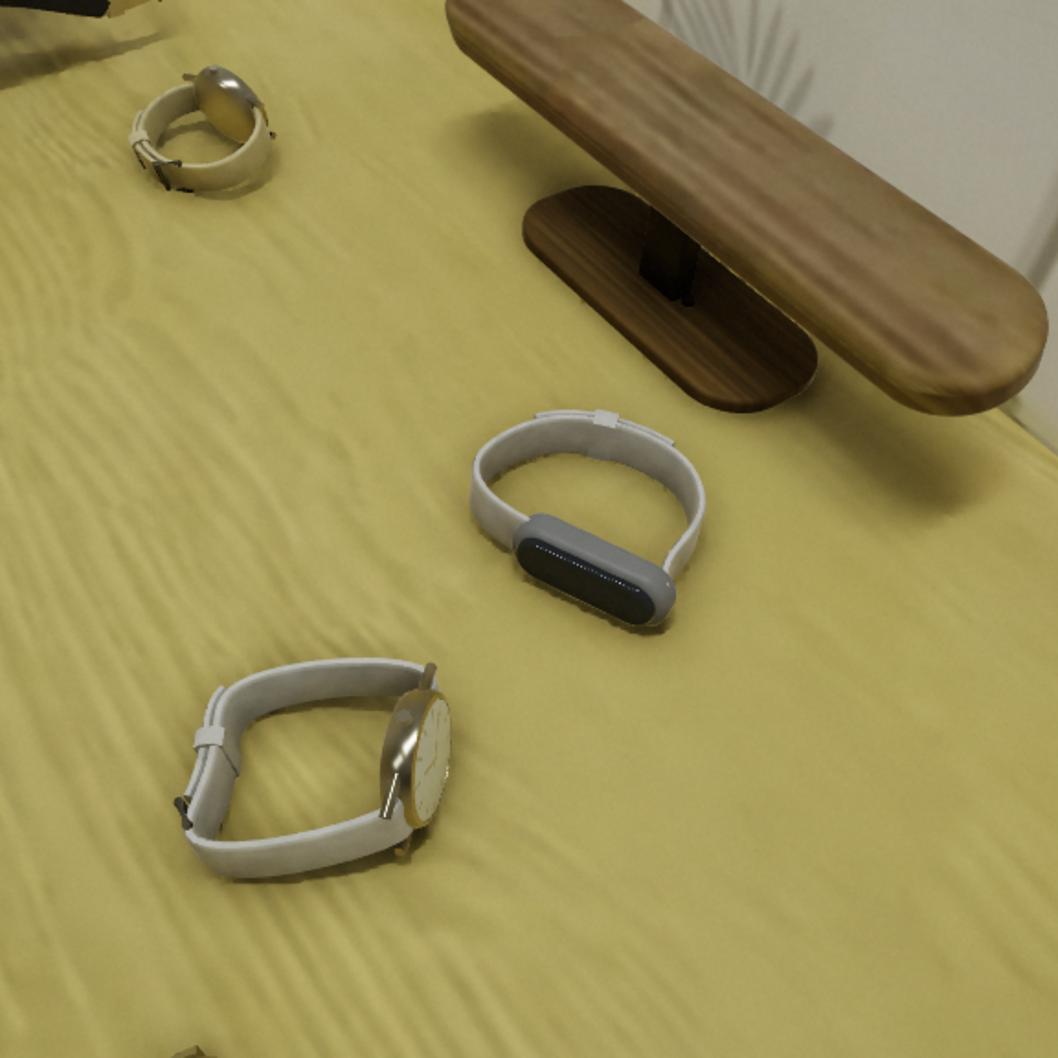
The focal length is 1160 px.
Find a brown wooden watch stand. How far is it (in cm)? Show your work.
Pixel: (845, 234)
Edges: (632, 345), (789, 115)
Span in pixels = √((789 − 632)² + (345 − 115)²) = 278 px
Physical span ≈ 8.9 cm
Distance = focal length × physical span / span in pixels = 1160 × 8.9 / 278 = 37.1 cm
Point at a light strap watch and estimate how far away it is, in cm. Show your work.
Pixel: (234, 101)
Edges: (154, 178), (255, 93)
Span in pixels = √((255 − 154)² + (178 − 93)²) = 132 px
Physical span ≈ 5.0 cm
Distance = focal length × physical span / span in pixels = 1160 × 5.0 / 132 = 43.9 cm
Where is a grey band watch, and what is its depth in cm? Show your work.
Pixel: (553, 562)
Edges: (481, 448), (692, 553)
Span in pixels = √((692 − 481)² + (553 − 448)²) = 236 px
Physical span ≈ 7.0 cm
Distance = focal length × physical span / span in pixels = 1160 × 7.0 / 236 = 34.4 cm
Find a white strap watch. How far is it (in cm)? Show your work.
Pixel: (210, 785)
Edges: (187, 786), (451, 742)
Span in pixels = √((451 − 187)² + (786 − 742)²) = 268 px
Physical span ≈ 6.2 cm
Distance = focal length × physical span / span in pixels = 1160 × 6.2 / 268 = 26.8 cm
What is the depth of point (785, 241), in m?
0.344
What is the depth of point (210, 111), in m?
0.456
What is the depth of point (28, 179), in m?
0.440
